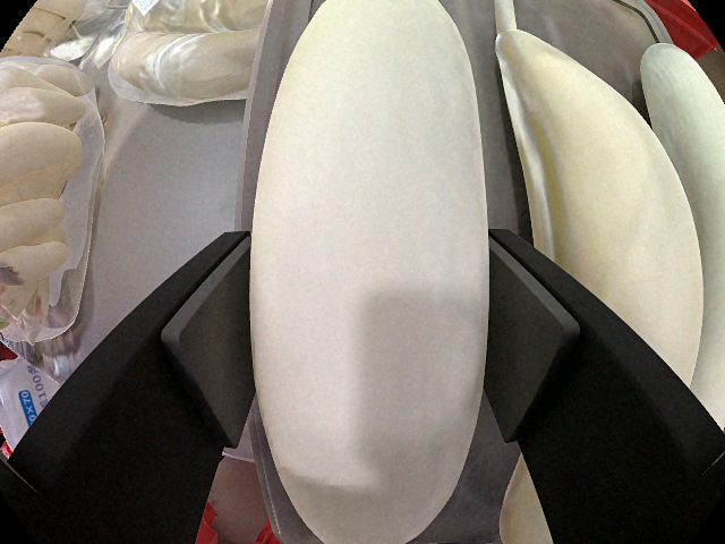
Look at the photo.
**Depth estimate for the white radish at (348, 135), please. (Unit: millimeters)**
35 mm

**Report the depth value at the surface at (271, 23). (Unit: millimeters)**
90 mm

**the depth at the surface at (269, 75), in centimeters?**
9.1 cm

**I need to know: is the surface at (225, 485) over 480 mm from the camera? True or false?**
True

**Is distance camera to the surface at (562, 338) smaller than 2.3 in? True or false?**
True

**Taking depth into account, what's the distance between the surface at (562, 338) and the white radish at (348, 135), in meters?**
0.038 m

